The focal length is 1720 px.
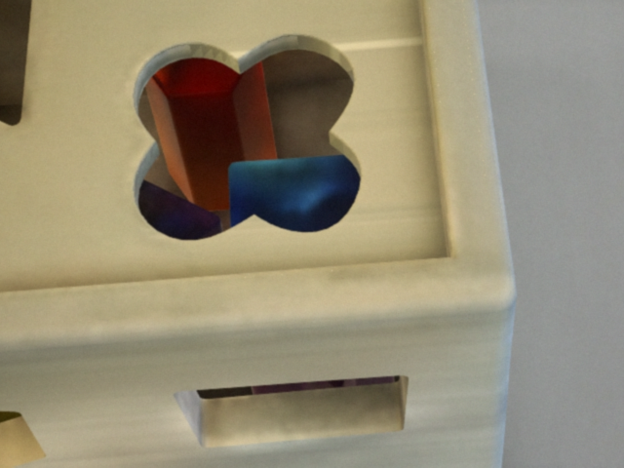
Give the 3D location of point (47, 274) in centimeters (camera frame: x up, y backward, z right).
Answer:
(-0.7, -28.4, -4.4)

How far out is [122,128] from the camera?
0.972 ft

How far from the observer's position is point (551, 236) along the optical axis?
1.400 ft

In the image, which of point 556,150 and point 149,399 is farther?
point 556,150

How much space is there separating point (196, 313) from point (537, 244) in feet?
0.58

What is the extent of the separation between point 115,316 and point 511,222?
0.18 m

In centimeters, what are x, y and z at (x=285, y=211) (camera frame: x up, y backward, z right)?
(0.4, -31.7, -0.5)

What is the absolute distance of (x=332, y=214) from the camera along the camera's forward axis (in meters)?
0.32

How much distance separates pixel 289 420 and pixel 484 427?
3.5 cm

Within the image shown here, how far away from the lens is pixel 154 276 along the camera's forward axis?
0.28m

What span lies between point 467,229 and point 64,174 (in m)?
0.07

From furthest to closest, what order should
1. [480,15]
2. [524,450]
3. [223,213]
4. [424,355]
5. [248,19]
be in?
1. [480,15]
2. [223,213]
3. [524,450]
4. [248,19]
5. [424,355]

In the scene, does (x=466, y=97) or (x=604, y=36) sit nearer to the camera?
(x=466, y=97)

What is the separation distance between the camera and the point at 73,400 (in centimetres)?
28.8

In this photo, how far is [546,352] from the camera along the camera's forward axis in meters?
0.41

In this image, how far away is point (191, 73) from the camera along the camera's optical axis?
15.07 inches

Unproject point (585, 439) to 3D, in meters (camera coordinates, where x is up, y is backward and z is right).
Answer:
(-0.048, -0.402, 0.064)

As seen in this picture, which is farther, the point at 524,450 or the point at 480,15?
the point at 480,15

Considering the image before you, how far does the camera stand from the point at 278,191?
1.045ft

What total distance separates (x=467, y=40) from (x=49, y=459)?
10.7 cm

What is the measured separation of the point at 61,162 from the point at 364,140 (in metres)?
0.05

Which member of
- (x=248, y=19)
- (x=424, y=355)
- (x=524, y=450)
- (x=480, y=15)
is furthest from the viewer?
(x=480, y=15)

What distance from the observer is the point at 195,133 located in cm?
39.4
